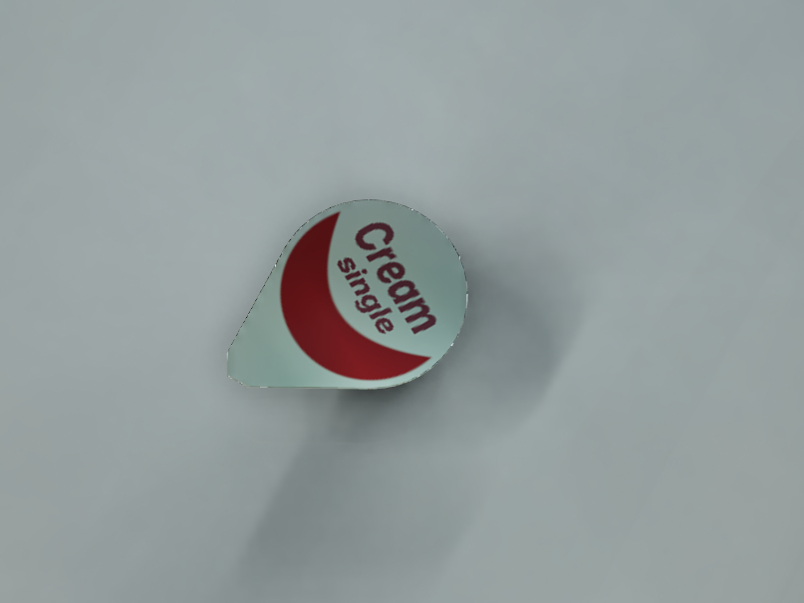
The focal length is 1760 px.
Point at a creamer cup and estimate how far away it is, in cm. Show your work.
Pixel: (401, 283)
Edges: (260, 292), (468, 295)
Size in the image = √((468 - 260)² + (295 - 292)²) = 208 px
Actual size ≈ 3.7 cm
Distance from the camera = focal length · actual size / size in the image = 1760 · 3.7 / 208 = 31.3 cm
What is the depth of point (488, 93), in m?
0.353
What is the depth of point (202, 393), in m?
0.333
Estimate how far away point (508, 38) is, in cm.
35.7
